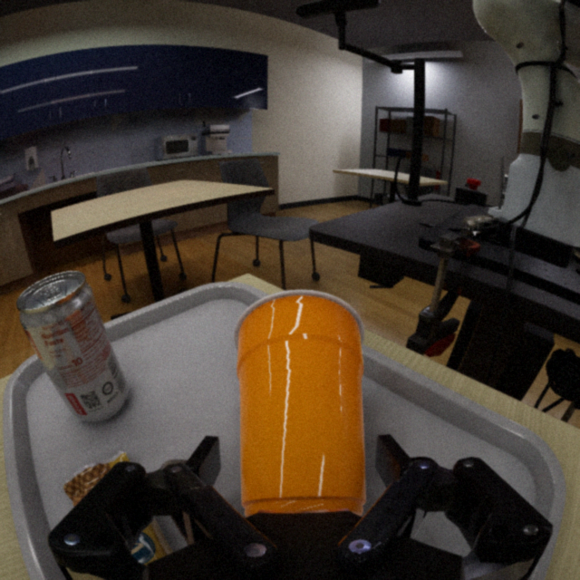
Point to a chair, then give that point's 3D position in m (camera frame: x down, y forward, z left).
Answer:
(248, 215), at (-0.503, 1.879, 0.277)

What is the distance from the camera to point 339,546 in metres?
0.050

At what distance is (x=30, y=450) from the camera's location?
13.1 cm

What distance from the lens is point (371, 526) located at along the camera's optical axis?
0.184 feet

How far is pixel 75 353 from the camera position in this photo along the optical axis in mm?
142

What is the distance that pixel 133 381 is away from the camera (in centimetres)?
21.7

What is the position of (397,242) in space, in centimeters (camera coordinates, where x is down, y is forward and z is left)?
(-6.0, 34.3, -13.5)

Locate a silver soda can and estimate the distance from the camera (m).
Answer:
[90, 354], 0.152 m

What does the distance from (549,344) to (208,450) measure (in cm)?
86.9

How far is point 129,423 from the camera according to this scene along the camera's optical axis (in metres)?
0.178

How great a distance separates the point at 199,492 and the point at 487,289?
0.293 m

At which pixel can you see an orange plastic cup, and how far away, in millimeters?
(284, 461), 105 millimeters

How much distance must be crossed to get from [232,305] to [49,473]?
10.17 inches

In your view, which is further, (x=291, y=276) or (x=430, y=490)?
(x=291, y=276)

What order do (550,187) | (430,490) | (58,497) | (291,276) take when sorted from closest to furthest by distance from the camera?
(430,490), (58,497), (550,187), (291,276)

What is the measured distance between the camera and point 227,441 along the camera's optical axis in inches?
6.86

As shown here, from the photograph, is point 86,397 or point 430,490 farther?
point 86,397

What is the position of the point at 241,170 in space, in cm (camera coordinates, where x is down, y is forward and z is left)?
(-76.1, 171.4, 30.9)

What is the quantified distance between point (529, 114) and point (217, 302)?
494 millimetres

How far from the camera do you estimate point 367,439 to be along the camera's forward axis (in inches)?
6.93
